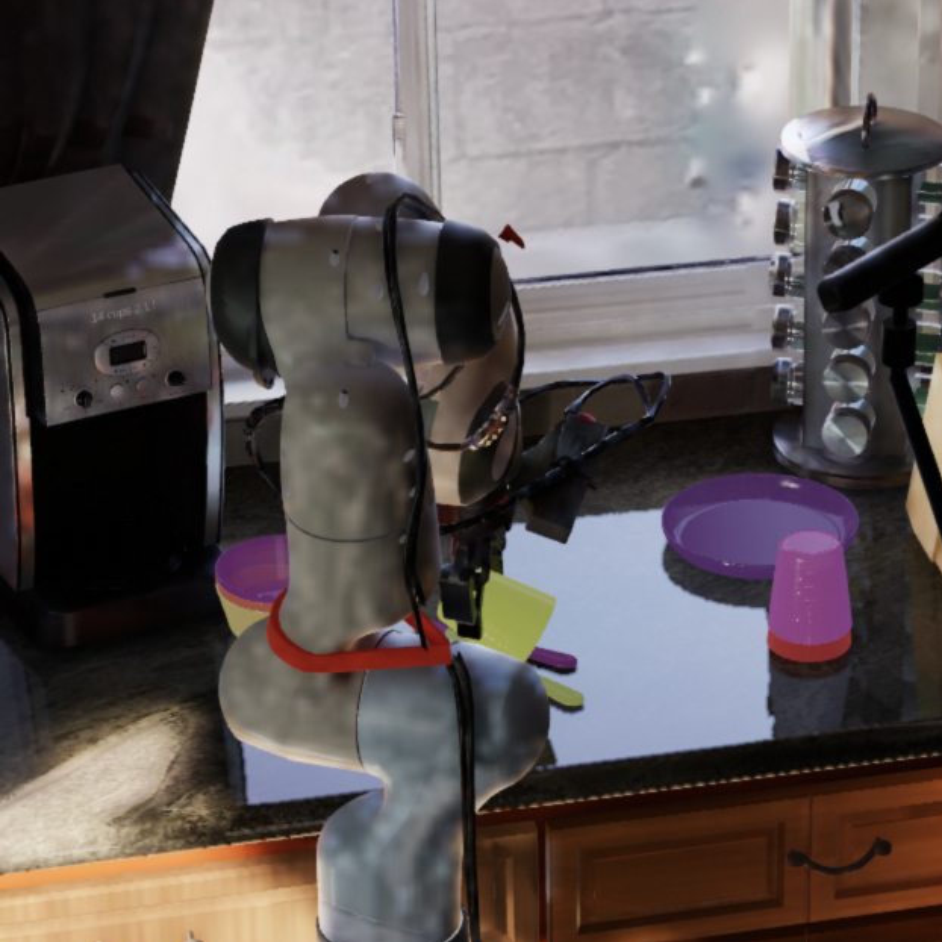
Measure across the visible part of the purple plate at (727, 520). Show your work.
Real size ≈ 18.5 cm
Edges: (662, 526), (858, 526)
Apparent size = 858 - 662 = 196 px
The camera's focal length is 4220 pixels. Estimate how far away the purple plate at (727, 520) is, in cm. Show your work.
Depth = focal length × real size / apparent size = 4220 × 18.5 / 196 = 398.3 cm
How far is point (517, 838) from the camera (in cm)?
365.5
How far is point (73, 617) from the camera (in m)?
3.777
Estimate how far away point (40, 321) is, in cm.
364.2
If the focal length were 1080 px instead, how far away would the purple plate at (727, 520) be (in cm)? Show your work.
Depth = focal length × real size / apparent size = 1080 × 18.5 / 196 = 101.9 cm
